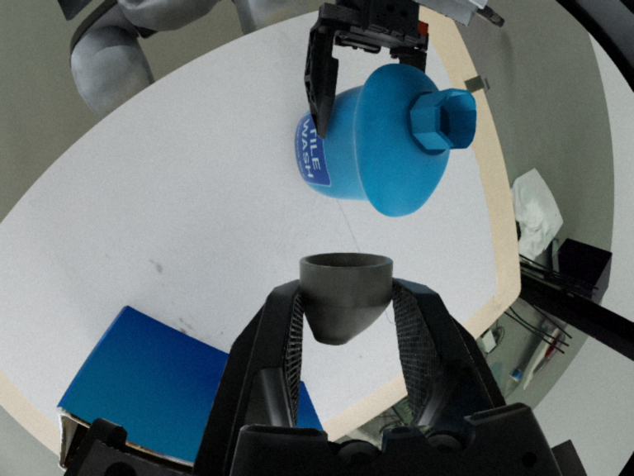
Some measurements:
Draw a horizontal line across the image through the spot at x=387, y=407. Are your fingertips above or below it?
above
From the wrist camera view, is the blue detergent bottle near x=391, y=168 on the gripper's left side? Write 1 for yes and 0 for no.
0
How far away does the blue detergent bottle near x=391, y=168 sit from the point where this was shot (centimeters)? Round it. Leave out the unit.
13
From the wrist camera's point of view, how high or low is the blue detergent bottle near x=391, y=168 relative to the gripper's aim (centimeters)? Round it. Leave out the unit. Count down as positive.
-4
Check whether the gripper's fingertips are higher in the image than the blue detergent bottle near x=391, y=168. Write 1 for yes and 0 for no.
0
